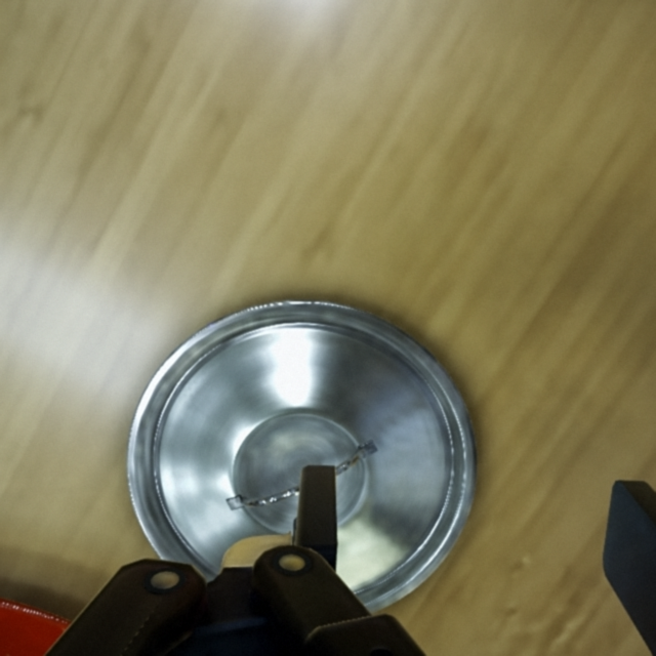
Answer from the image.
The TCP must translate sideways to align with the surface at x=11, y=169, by 0.135 m left.
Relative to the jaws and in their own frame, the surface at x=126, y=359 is 0.101 m left, 0.002 m up and 0.104 m forward.
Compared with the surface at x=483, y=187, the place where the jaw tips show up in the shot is lower.
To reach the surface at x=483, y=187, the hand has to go right.
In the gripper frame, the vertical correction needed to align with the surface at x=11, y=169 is 0.066 m up.
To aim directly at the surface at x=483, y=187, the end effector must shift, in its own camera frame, up.
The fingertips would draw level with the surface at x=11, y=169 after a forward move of 0.104 m.
